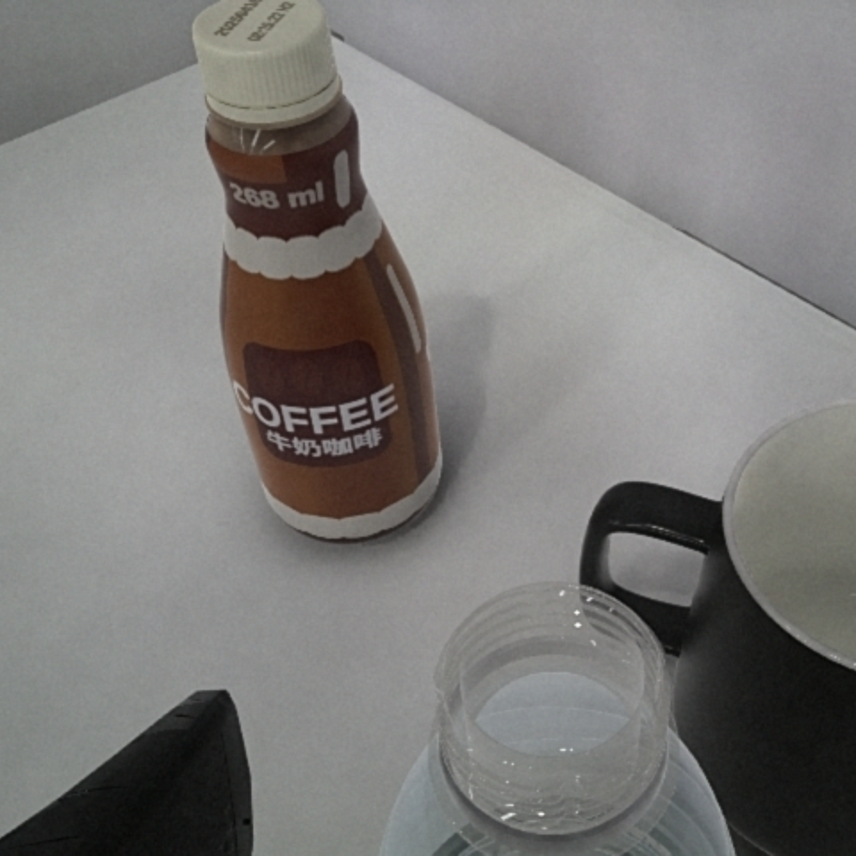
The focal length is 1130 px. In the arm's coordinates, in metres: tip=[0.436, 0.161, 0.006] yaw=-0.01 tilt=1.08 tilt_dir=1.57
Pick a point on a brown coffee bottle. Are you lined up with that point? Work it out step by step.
Brown coffee bottle: pixel (332, 378)
Where the gripper would land if lowered straight down: (567, 822)
Gap right in the image ≈ -0.066 m
Gap up in the image ≈ 0.163 m
Image right, in the arm's axes = (cos(yaw), sin(yaw)) = (cos(-0.01), sin(-0.01)) = (1.000, -0.010)
Image up, in the arm's axes = (-sin(yaw), cos(yaw)) = (0.010, 1.000)
Move = gap right × image right + gap up × image up = -0.066 × (1.000, -0.010) + 0.163 × (0.010, 1.000) = (-0.064, 0.164) m
Goal = tip + move = (0.436, 0.161) + (-0.064, 0.164) = (0.372, 0.325) m
Distance to move = √((-0.064)² + 0.164²) = 0.176 m
Lined up (within 0.02 m)? 0.176 ≥ 0.02, so no
